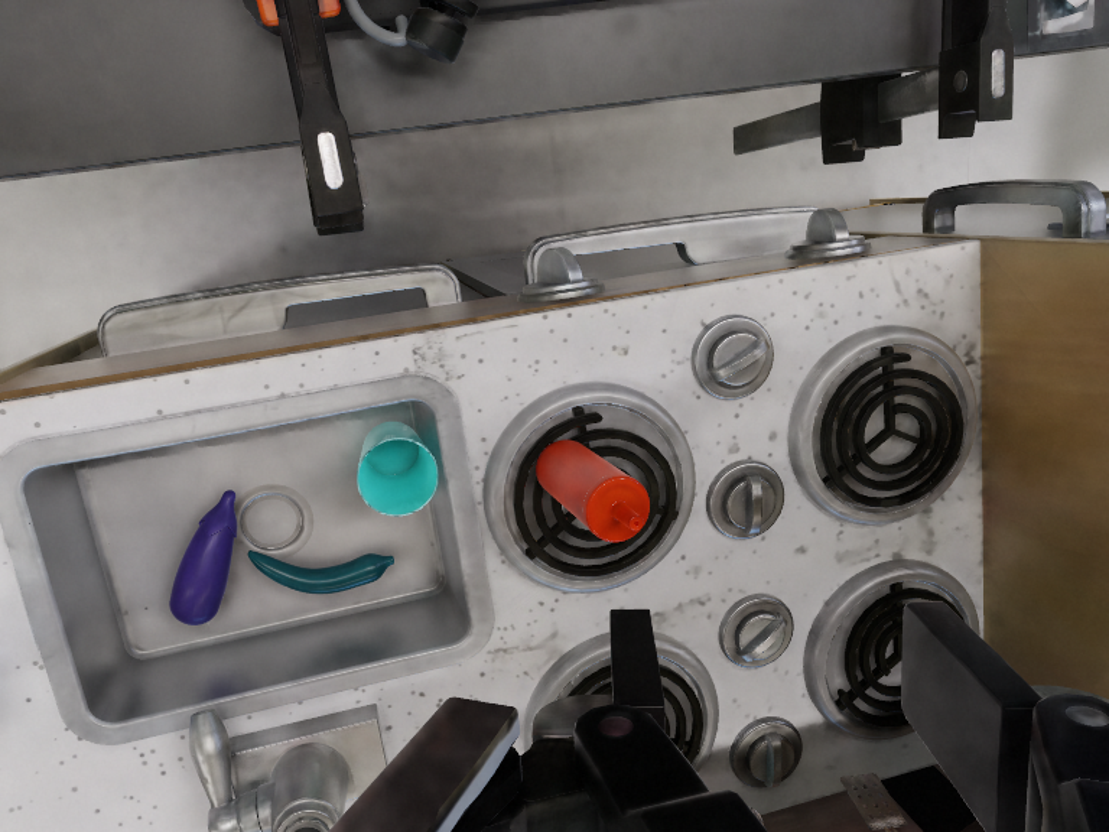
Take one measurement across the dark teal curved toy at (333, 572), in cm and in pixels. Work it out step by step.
True size ≈ 7.8 cm
Opposite edges: (260, 571), (382, 574)
Apparent size = √((382 - 260)² + (574 - 571)²) = 122 px
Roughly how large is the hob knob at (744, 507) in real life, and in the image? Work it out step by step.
True size ≈ 3.5 cm
Opposite edges: (732, 524), (766, 480)
Apparent size = √((766 - 732)² + (524 - 480)²) = 56 px
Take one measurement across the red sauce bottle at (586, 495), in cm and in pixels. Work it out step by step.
True size ≈ 3.3 cm
Opposite edges: (571, 512), (613, 466)
Apparent size = √((613 - 571)² + (512 - 466)²) = 62 px
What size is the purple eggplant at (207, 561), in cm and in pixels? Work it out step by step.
True size ≈ 8.8 cm
Opposite edges: (187, 623), (231, 489)
Apparent size = √((231 - 187)² + (623 - 489)²) = 141 px
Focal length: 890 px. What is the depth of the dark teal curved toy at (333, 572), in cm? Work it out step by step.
Distance = focal length · true size / apparent size = 890 · 7.8 / 122 = 56.9 cm
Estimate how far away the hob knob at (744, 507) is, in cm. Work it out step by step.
Distance = focal length · true size / apparent size = 890 · 3.5 / 56 = 55.6 cm
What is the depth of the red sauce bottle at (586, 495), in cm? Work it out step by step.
Distance = focal length · true size / apparent size = 890 · 3.3 / 62 = 47.4 cm
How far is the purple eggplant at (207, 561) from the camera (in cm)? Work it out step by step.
Distance = focal length · true size / apparent size = 890 · 8.8 / 141 = 55.5 cm
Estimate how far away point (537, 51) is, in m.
0.351
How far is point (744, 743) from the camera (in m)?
0.616
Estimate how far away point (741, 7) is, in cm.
36.5
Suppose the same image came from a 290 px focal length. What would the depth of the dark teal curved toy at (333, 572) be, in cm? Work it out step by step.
Distance = focal length · true size / apparent size = 290 · 7.8 / 122 = 18.5 cm
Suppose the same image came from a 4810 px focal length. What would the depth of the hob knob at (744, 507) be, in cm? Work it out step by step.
Distance = focal length · true size / apparent size = 4810 · 3.5 / 56 = 300.6 cm
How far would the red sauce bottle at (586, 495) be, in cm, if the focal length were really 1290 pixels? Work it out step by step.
Distance = focal length · true size / apparent size = 1290 · 3.3 / 62 = 68.7 cm
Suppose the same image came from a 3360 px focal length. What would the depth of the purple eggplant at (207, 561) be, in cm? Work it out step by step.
Distance = focal length · true size / apparent size = 3360 · 8.8 / 141 = 209.7 cm
